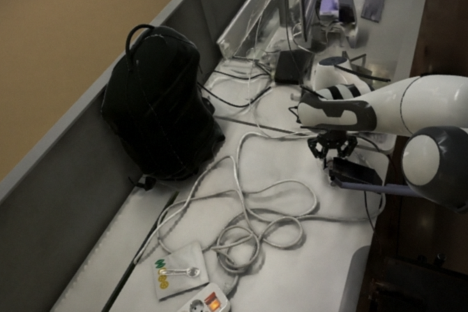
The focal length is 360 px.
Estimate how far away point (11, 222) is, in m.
0.893
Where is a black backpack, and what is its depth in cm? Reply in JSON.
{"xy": [156, 105], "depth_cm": 106.1}
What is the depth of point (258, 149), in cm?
126.7
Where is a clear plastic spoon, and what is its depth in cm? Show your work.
Pixel: (192, 272)
Edges: (159, 272), (200, 272)
Apparent size = 200 - 159 = 41 px
Real size ≈ 12.0 cm
Depth = focal length · real size / apparent size = 360 · 12.0 / 41 = 105.4 cm
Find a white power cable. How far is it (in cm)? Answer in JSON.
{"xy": [280, 220], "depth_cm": 104.1}
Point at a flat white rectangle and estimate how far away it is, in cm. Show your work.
Pixel: (185, 260)
Edges: (154, 277), (204, 261)
Apparent size = √((204 - 154)² + (277 - 261)²) = 52 px
Real size ≈ 15.2 cm
Depth = focal length · real size / apparent size = 360 · 15.2 / 52 = 105.2 cm
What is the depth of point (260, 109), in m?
1.402
